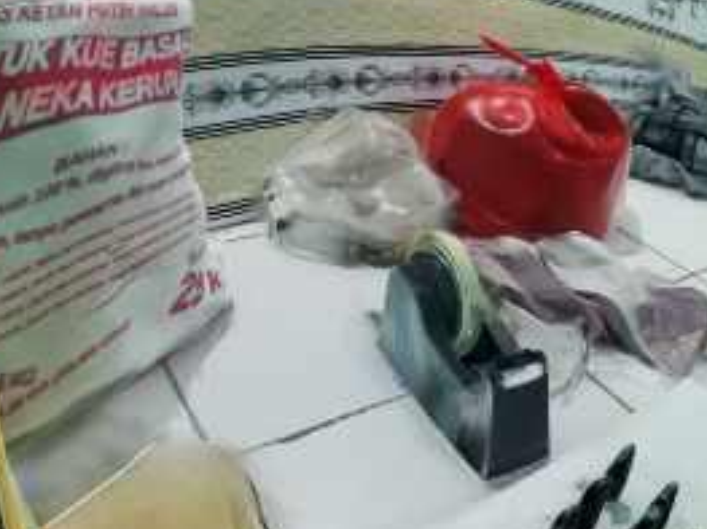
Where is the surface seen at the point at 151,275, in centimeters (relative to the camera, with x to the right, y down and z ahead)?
(-13.0, 0.4, 37.2)

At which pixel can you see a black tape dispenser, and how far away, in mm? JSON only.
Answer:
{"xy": [452, 382], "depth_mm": 391}

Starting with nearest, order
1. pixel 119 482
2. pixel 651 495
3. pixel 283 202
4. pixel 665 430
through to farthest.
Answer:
pixel 651 495 → pixel 665 430 → pixel 119 482 → pixel 283 202

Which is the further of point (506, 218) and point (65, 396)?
point (506, 218)

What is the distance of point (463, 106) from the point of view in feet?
2.231

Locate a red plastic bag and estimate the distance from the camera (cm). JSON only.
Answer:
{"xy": [498, 130], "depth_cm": 65.6}

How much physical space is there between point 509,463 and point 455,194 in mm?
374

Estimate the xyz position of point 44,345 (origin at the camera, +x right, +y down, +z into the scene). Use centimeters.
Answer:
(-17.8, 4.1, 31.0)

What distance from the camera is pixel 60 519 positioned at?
1.001ft

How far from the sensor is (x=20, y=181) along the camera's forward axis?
276 mm

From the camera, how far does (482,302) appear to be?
1.314 feet

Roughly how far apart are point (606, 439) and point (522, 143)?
1.488ft

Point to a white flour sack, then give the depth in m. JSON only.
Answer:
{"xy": [55, 14], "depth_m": 0.272}

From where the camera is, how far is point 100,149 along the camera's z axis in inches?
11.91

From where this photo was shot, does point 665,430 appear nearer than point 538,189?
Yes

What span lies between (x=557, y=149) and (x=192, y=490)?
1.746 feet

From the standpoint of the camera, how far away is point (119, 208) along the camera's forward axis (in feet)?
1.051

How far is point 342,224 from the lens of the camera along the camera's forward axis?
0.617m

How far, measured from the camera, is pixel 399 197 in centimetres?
67.4

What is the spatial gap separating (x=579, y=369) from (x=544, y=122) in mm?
305
